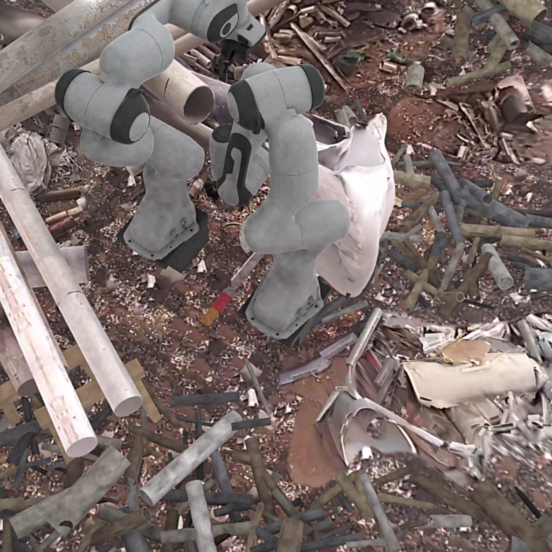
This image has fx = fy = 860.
which farther the long pinkish-white pole at (x=38, y=338) or the point at (x=374, y=314) ... point at (x=374, y=314)
which farther the light grey cracked pole at (x=82, y=324) or the point at (x=433, y=100) ... point at (x=433, y=100)
which farther the long curved beam at (x=61, y=28) or the point at (x=437, y=179) ... point at (x=437, y=179)
the cream half pipe at (x=437, y=374) camera depth (cm) ... 230
the long curved beam at (x=61, y=28) / the cream half pipe at (x=437, y=374) distance (cm) ... 129
far object the point at (x=449, y=292) vs the point at (x=254, y=214) ... point at (x=449, y=292)
direct distance the point at (x=156, y=454)–the point at (x=449, y=292) (cm) ... 92
